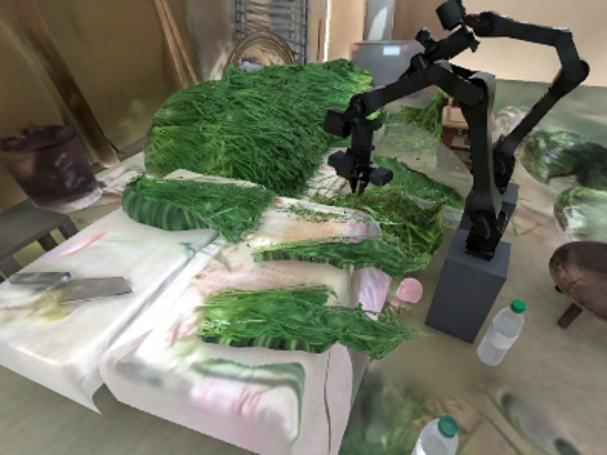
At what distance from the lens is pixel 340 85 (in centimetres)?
189.7

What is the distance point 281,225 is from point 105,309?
16.53 inches

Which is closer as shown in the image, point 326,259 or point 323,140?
point 326,259

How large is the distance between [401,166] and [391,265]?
3.001ft

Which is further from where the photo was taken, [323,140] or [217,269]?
[323,140]

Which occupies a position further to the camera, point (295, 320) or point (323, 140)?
point (323, 140)

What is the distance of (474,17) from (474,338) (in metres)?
0.849

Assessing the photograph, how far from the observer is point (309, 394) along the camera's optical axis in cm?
55.3

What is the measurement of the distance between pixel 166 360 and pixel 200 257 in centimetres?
25.7

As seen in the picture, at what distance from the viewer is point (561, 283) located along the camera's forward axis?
78.1 centimetres

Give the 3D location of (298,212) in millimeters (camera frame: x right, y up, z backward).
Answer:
(-10, 40, -858)

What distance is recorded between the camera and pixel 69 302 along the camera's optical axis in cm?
67.9

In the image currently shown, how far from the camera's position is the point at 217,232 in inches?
33.91

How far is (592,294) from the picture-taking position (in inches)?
28.31

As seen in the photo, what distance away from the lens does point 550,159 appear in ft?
4.653

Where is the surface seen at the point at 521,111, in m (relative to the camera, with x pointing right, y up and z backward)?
(1.319, 0.704, -1.736)

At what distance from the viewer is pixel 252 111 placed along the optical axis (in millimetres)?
1566
